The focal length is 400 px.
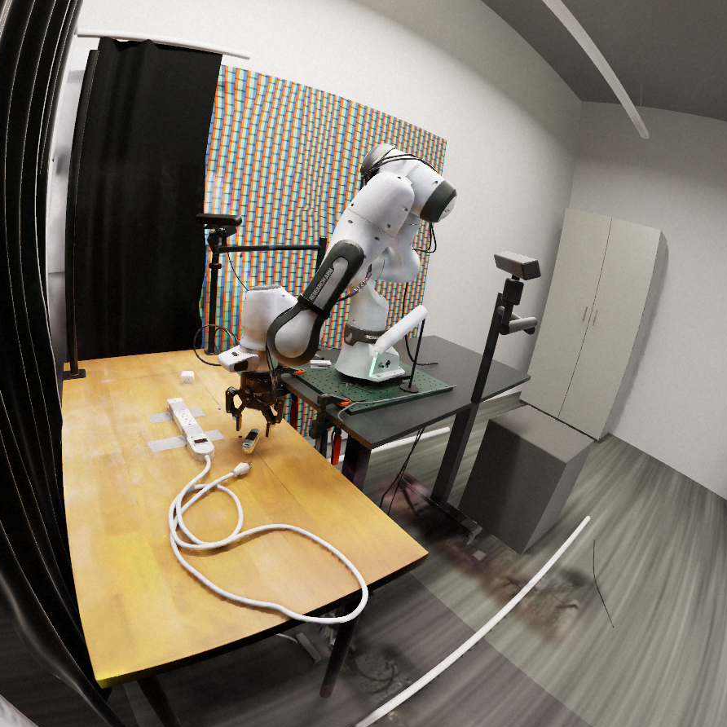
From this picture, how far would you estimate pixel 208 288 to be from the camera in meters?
1.585

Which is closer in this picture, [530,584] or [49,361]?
[49,361]

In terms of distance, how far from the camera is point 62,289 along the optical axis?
1.207 meters

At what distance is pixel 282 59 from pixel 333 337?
143.2 cm

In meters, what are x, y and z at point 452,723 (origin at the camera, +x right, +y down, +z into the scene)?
(0.314, 1.121, 0.869)

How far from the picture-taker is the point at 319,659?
1.047 meters

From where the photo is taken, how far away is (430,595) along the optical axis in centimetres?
140.9

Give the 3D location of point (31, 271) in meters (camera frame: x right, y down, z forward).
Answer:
(-0.652, -0.198, 0.581)

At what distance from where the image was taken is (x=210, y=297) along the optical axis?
4.531 ft

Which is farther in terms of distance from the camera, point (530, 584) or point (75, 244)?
point (530, 584)

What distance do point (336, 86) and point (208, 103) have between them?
2.369 feet

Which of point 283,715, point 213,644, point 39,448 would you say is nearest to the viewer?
point 213,644

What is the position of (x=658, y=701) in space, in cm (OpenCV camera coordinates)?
(122.5, 128.7, 84.9)

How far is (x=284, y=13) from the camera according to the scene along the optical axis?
1.305 m

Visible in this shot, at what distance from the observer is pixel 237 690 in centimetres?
87.9

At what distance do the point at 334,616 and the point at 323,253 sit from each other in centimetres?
138.7

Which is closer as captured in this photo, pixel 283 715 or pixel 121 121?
pixel 283 715

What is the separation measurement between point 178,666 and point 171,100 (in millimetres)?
1612

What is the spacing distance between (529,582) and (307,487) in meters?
1.315

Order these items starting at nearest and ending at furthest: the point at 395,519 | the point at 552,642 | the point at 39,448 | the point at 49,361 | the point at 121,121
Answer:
the point at 39,448
the point at 49,361
the point at 121,121
the point at 552,642
the point at 395,519

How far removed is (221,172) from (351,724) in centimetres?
205.0

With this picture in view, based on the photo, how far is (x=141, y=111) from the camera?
3.441 ft

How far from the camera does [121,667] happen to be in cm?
33.6
